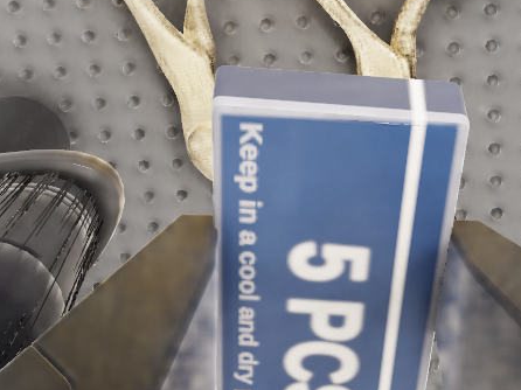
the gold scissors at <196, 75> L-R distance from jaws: 2 centimeters to the left.
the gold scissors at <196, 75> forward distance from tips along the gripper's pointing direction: 12 centimeters.
